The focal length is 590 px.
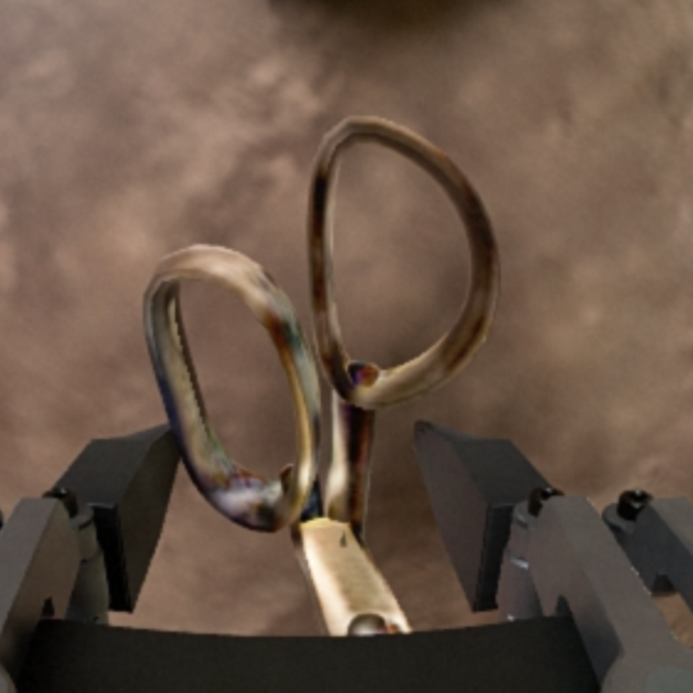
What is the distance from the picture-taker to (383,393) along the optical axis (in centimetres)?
12.3

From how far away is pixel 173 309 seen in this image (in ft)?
0.404

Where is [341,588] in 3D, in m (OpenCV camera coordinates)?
(0.000, 0.061, 0.141)

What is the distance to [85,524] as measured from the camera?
7.2 cm

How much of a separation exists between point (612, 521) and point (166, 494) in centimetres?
8.5

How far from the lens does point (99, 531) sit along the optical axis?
8.1cm

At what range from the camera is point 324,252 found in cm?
11.2

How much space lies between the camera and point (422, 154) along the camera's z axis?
10.4 cm

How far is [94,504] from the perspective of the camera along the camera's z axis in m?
0.080

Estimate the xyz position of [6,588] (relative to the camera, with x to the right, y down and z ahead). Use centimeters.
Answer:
(-3.0, 2.3, 4.4)

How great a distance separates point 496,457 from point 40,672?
0.265 feet

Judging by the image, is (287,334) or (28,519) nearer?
(28,519)

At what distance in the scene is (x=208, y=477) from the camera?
129 millimetres

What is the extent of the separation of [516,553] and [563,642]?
2.9 cm

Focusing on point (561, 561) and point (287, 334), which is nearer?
point (561, 561)
